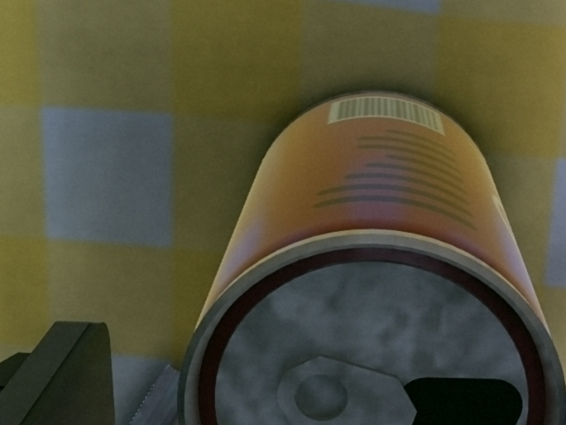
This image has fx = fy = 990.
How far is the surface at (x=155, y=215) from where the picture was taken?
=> About 21.4 cm
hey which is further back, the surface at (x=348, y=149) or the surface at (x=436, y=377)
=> The surface at (x=348, y=149)
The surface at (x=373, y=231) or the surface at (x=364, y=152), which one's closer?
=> The surface at (x=373, y=231)
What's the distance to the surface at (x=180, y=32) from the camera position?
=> About 20.1 cm
